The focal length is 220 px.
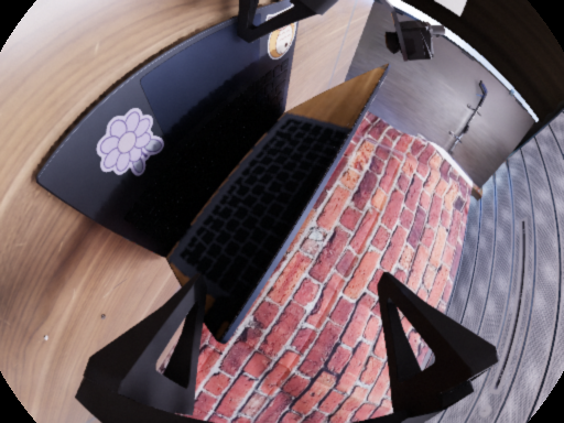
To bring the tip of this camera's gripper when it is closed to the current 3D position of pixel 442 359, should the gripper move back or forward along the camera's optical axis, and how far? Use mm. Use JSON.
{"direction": "back", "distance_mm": 62}

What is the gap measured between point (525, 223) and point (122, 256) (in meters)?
2.016

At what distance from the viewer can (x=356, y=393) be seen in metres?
0.528

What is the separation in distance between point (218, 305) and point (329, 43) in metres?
0.497

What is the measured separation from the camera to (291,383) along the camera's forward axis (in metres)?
0.553

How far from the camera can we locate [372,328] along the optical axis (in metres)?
0.653

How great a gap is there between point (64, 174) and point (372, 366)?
0.850 meters

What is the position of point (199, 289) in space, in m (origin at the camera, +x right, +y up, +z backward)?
(-0.044, -0.041, -0.108)

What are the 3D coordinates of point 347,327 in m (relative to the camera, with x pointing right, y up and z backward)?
(0.213, -0.378, -0.637)

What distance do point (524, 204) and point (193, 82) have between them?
6.733ft

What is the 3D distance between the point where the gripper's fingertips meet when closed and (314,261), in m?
0.610

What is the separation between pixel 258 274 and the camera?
10.5 centimetres

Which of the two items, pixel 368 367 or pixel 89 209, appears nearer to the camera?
pixel 89 209

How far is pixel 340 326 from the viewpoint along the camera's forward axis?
63.5cm

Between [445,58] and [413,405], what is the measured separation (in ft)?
6.590

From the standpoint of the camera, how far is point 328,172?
0.128m

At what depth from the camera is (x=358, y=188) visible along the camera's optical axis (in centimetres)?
81.9

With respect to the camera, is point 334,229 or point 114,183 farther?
point 334,229

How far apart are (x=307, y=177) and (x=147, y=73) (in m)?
0.123

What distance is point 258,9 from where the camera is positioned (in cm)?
14.0

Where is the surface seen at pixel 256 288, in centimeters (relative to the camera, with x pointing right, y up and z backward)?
(-1.2, -3.6, -10.0)

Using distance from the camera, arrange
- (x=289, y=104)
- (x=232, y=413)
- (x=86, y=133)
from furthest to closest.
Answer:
(x=232, y=413)
(x=289, y=104)
(x=86, y=133)

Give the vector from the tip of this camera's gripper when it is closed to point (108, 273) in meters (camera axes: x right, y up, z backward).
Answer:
(-0.180, -0.023, -0.054)

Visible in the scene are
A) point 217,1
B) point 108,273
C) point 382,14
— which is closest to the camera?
point 217,1

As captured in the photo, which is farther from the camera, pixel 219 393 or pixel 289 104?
pixel 219 393

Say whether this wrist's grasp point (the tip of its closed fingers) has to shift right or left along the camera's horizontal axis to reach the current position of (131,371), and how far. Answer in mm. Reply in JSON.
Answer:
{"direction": "left", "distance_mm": 53}

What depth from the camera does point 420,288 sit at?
708 millimetres
